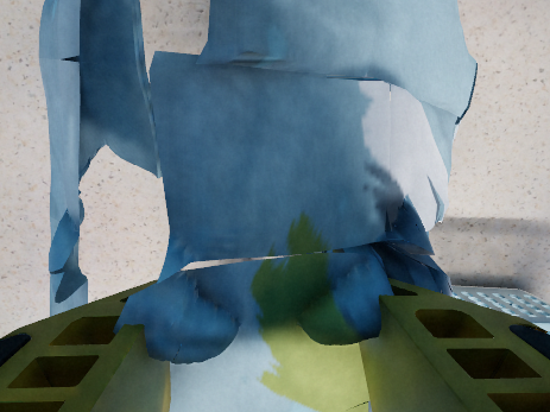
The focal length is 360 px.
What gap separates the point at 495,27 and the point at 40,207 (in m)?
0.409

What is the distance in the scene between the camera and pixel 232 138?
0.264ft

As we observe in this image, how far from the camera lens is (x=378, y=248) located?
10.7 centimetres

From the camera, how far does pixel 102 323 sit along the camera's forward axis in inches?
2.94

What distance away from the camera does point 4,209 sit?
0.996ft

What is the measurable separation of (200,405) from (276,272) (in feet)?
0.128

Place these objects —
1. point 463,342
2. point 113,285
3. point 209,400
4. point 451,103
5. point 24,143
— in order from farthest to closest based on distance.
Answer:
point 113,285, point 24,143, point 451,103, point 209,400, point 463,342

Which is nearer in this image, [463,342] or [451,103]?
[463,342]

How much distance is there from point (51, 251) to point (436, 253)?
33.1cm

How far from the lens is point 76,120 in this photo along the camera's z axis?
8.5 cm

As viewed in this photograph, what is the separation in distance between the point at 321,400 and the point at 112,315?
0.062 meters

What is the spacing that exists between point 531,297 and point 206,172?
0.373 metres

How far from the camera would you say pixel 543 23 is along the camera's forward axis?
308mm

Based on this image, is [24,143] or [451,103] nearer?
[451,103]

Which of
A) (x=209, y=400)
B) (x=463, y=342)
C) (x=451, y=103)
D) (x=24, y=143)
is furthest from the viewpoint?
(x=24, y=143)

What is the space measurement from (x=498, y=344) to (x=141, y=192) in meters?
0.293

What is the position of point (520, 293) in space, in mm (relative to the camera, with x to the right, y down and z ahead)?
(225, 80, 344)

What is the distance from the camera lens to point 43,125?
0.956 feet

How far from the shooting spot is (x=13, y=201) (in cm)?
30.3

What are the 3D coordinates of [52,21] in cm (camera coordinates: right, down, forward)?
(-5.7, -4.7, 9.1)

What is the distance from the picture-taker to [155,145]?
125 millimetres

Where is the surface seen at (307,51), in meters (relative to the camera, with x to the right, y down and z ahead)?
(0.008, -0.037, 0.088)

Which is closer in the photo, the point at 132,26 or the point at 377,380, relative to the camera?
the point at 377,380
